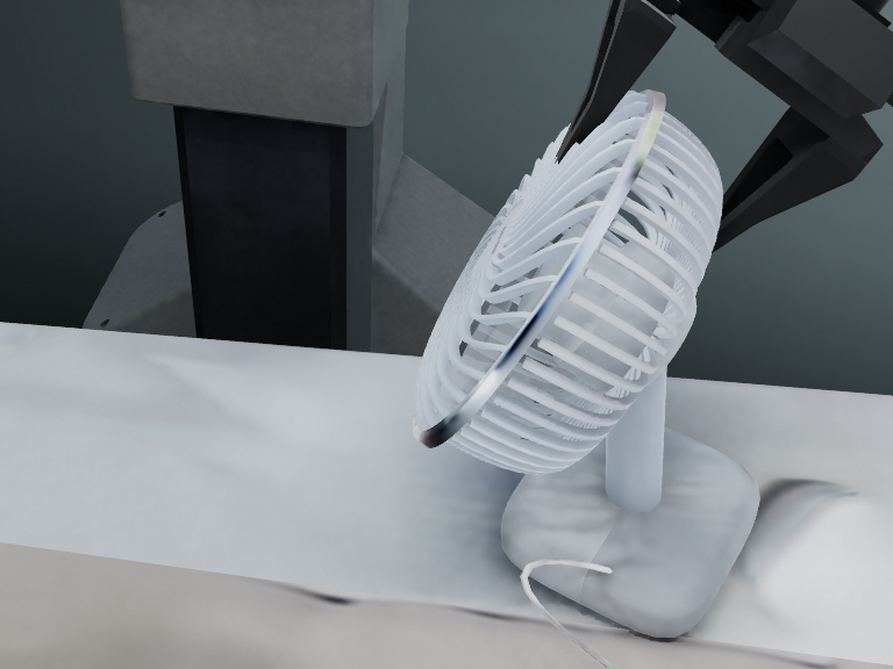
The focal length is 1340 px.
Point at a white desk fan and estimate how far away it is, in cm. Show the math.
Pixel: (588, 295)
Endpoints: (547, 146), (604, 616)
Span in pixels = sqrt((604 - 547)**2 + (616 - 146)**2) = 473 px
Actual span ~ 20.8 cm
Depth = focal length * actual span / span in pixels = 1340 * 20.8 / 473 = 58.9 cm
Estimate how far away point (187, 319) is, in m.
1.280
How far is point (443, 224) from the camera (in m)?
1.325
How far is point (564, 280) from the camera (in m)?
0.476
